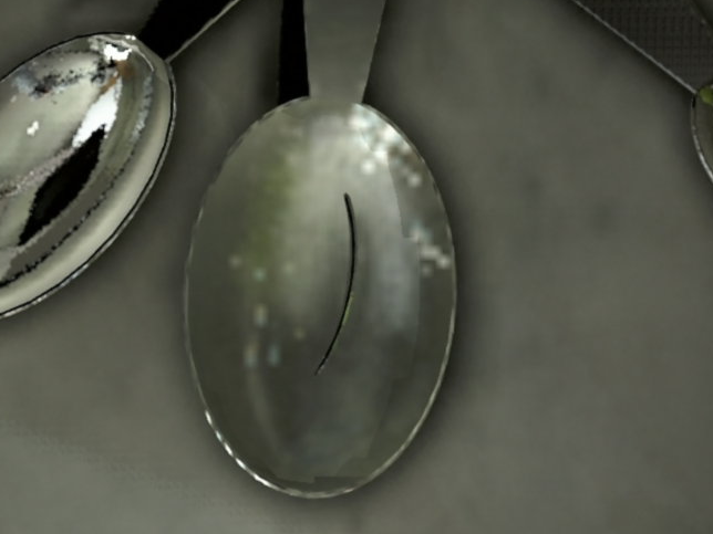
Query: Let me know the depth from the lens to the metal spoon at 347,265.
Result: 50.4 cm
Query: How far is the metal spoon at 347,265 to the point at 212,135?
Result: 3.1 cm
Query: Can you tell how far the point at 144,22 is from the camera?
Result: 51.8 cm
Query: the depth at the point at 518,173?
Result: 50.9 cm
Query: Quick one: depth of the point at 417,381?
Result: 49.6 cm
